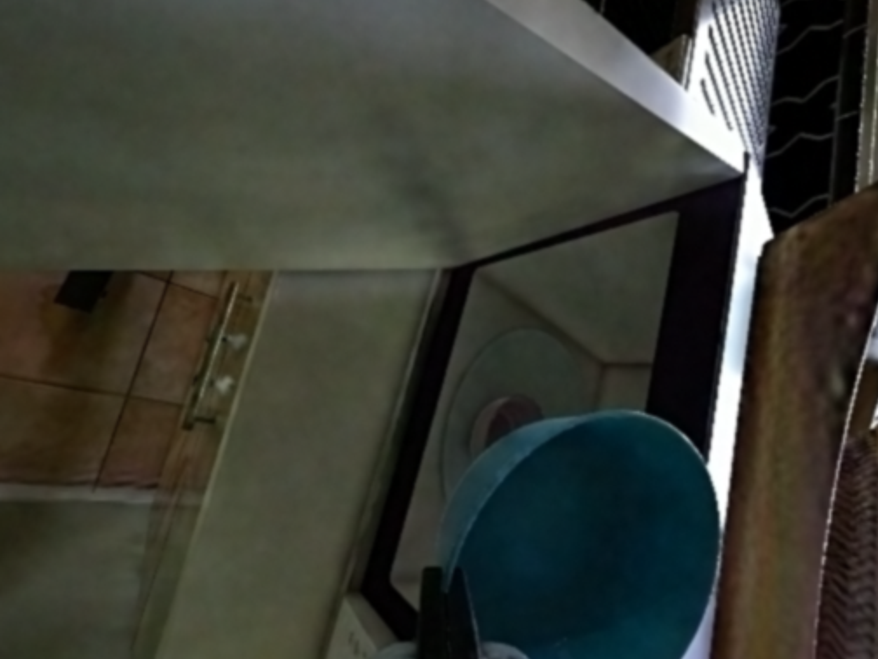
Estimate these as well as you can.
- fingertip plane to the wooden tray at (868, 237): 3.5 in
- TCP aim correction toward the wooden tray at (868, 237): right: 9.5 in, then up: 5.6 in
